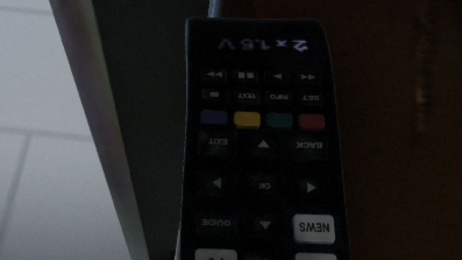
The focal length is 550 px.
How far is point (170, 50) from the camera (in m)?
0.52
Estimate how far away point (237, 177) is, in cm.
14.5
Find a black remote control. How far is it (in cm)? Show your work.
Position in the image: (241, 250)
Edges: (179, 253), (350, 253)
Apparent size = 350 - 179 = 171 px
True size ≈ 4.2 cm
Depth = focal length · true size / apparent size = 550 · 4.2 / 171 = 13.5 cm
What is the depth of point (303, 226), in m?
0.14
